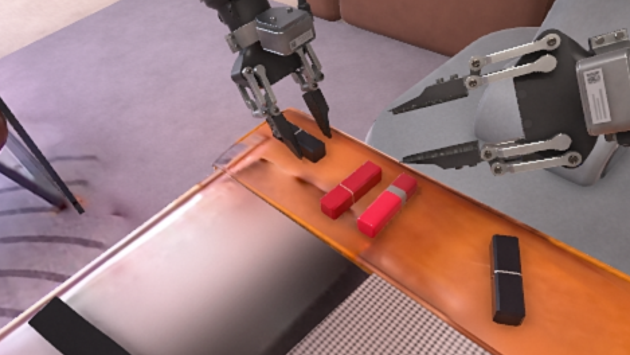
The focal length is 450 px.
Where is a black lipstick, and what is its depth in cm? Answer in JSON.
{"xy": [504, 297], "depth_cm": 35.1}
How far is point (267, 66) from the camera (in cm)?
46.5
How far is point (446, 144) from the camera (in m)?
0.754
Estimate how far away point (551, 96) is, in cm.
29.4
